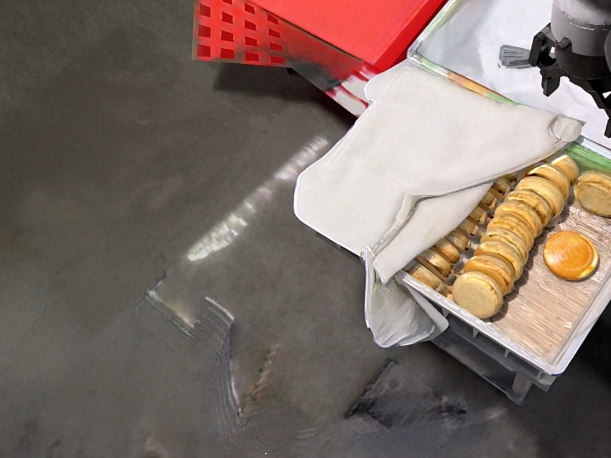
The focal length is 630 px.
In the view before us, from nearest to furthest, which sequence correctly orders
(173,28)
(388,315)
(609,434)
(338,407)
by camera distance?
1. (388,315)
2. (609,434)
3. (338,407)
4. (173,28)

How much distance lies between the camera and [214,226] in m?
2.362

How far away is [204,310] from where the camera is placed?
2.257 meters

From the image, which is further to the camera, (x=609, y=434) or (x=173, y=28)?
(x=173, y=28)

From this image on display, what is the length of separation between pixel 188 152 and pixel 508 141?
5.070 feet

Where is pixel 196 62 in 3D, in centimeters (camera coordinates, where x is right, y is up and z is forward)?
(-46.2, 70.7, 265.4)

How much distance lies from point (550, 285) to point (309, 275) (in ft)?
3.557

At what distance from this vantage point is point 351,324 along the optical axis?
210.6 centimetres

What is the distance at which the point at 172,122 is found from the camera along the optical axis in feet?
8.458

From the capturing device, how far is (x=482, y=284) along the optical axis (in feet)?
3.842

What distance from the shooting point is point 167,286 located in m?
2.326

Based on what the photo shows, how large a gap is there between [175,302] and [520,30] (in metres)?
1.481

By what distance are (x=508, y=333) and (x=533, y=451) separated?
0.828 meters

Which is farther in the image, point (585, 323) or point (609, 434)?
point (609, 434)

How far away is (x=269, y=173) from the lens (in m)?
2.381

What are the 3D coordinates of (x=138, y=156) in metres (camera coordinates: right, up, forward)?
(-0.685, 0.297, 2.562)

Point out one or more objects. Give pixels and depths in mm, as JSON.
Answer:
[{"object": "white crate", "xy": [447, 306], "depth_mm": 1150}, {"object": "golden pastry", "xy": [536, 223], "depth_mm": 1199}, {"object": "white cloth cover", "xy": [403, 199], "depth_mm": 1232}]

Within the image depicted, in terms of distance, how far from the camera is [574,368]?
1889 millimetres
